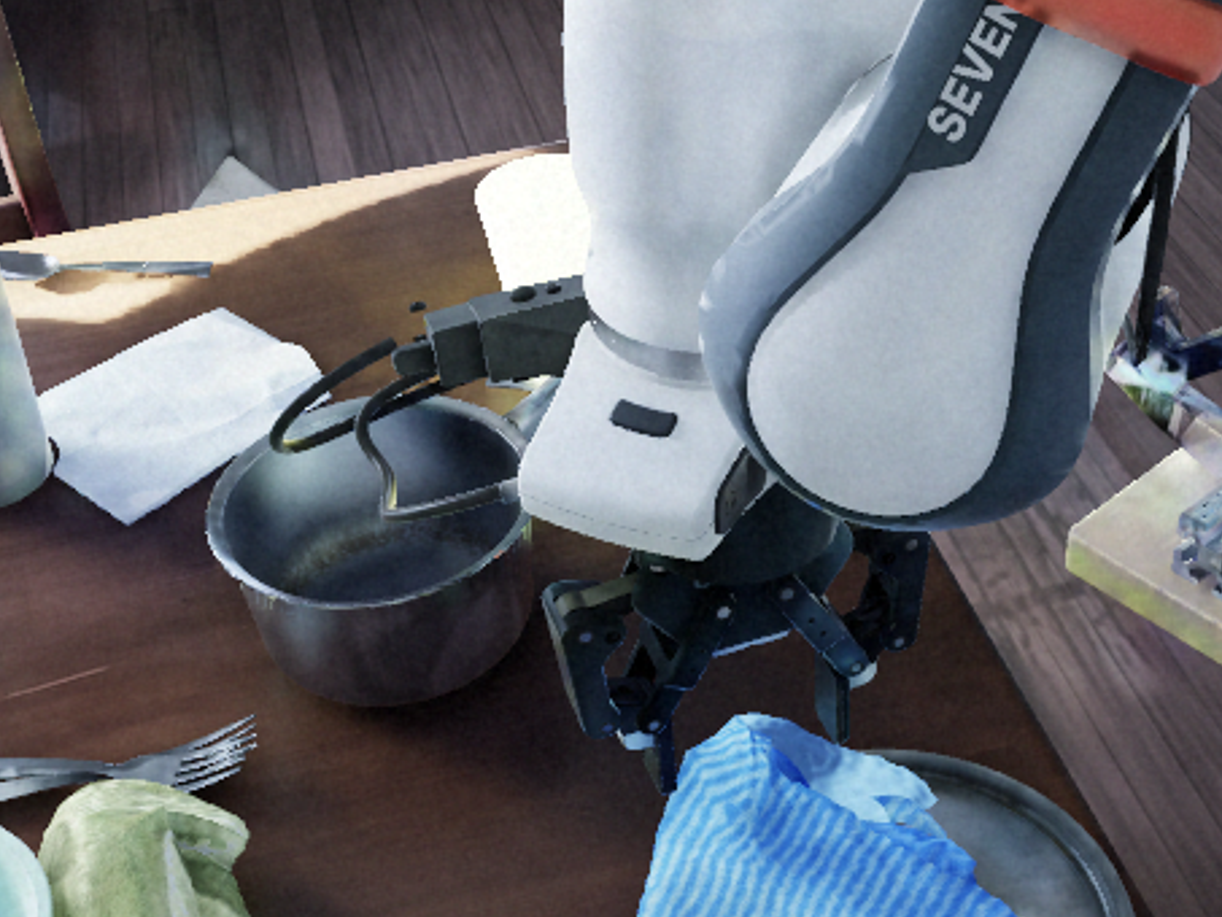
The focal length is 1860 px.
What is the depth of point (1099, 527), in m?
0.90
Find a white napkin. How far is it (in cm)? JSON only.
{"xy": [222, 373], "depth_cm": 107.0}
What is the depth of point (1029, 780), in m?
0.81
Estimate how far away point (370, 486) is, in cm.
93.9
